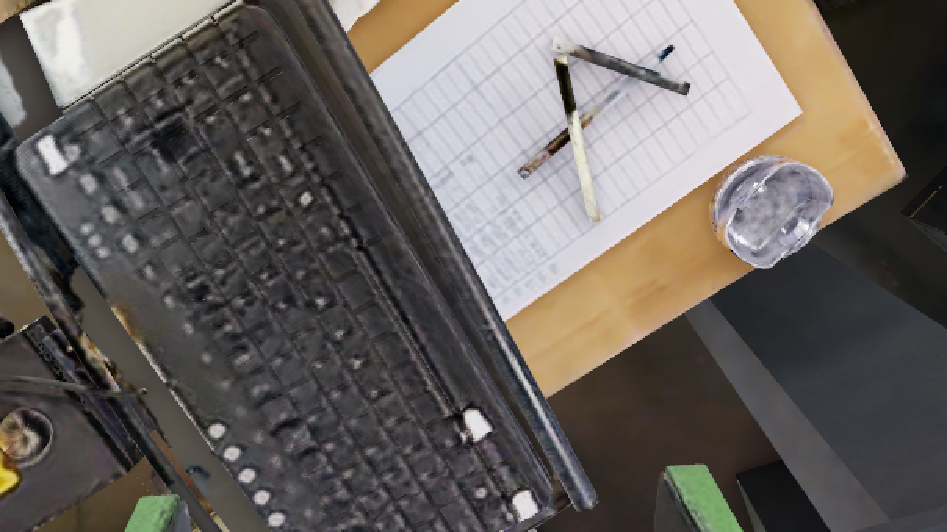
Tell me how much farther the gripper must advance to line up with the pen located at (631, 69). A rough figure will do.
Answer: 0.42 m
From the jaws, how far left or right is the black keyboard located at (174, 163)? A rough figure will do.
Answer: 0.12 m to the left
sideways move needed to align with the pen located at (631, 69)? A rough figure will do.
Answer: 0.16 m to the right
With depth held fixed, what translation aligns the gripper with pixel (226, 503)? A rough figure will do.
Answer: 0.12 m to the left / 0.21 m down
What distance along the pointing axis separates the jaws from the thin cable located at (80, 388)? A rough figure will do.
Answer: 0.26 m
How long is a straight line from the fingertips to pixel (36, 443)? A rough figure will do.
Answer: 0.38 m
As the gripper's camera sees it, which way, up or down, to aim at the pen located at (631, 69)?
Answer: up
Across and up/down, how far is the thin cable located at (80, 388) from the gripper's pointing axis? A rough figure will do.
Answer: 0.19 m to the left / 0.12 m down
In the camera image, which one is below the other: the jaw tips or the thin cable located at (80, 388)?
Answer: the jaw tips
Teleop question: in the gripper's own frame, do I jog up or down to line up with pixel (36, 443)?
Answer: down
